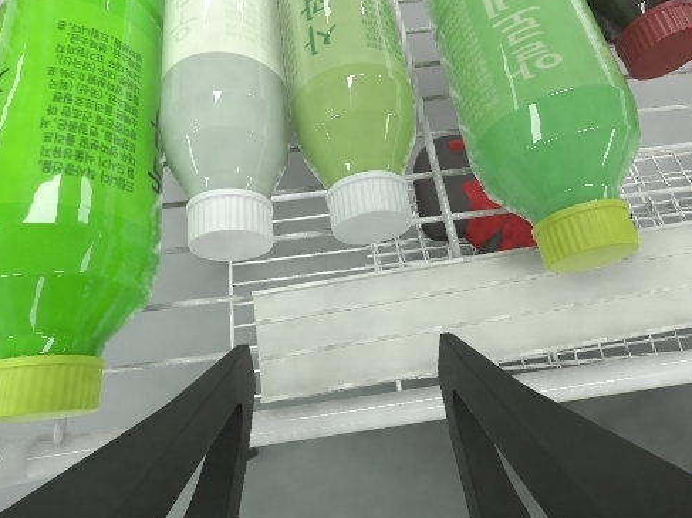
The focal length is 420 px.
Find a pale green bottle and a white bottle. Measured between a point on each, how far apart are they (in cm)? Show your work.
Pale green bottle: pixel (324, 65), depth: about 15.8 cm
White bottle: pixel (209, 21), depth: about 16.4 cm
Offset in the image plane: about 4.9 cm
Depth offset = 16.4 - 15.8 = 0.6 cm
Total distance = sqrt(offset in the image plane^2 + depth offset^2) = sqrt(4.9^2 + 0.6^2) = 4.9 cm
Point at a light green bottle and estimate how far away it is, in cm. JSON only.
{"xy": [544, 134], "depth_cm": 14.2}
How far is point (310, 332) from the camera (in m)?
0.16
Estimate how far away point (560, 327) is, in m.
0.17
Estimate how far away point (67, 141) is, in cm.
13.5
